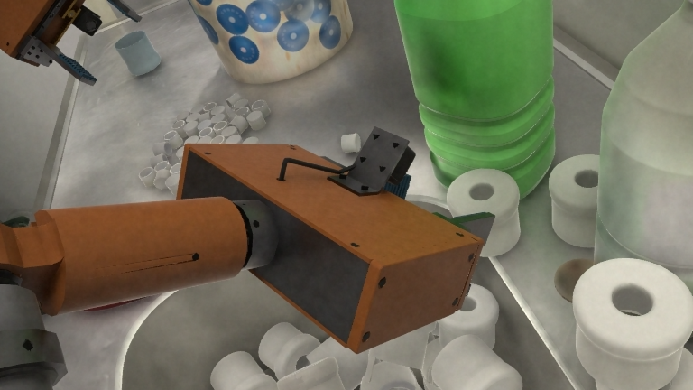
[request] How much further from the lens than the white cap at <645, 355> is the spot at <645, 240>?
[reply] 4.1 cm
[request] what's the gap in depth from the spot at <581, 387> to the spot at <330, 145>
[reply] 26.1 cm
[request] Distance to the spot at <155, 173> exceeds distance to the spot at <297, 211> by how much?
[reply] 40.9 cm
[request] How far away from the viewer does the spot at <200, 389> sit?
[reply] 58.3 cm
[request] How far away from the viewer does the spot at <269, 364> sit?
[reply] 56.0 cm
